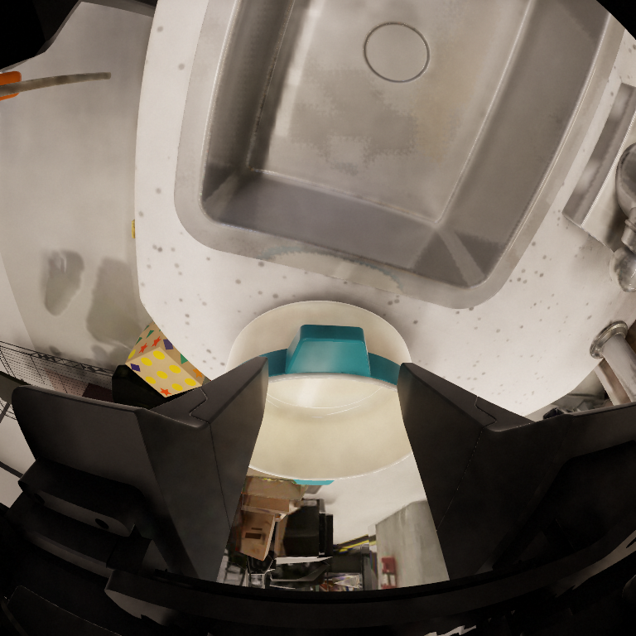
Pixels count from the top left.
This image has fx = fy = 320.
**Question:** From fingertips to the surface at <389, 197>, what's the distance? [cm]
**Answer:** My estimate: 14.5 cm.

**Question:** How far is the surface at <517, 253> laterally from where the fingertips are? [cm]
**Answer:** Best guess: 10.6 cm to the right.

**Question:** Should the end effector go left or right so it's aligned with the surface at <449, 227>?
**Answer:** Right, judging by the image.

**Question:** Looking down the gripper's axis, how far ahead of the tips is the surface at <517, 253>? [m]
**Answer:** Estimated 0.059 m.

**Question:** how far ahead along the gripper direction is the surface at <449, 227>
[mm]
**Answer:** Roughly 115 mm ahead of the tips.

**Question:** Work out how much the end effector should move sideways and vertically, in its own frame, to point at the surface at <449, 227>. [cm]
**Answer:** Move the gripper 8.5 cm to the right and 4.7 cm up.

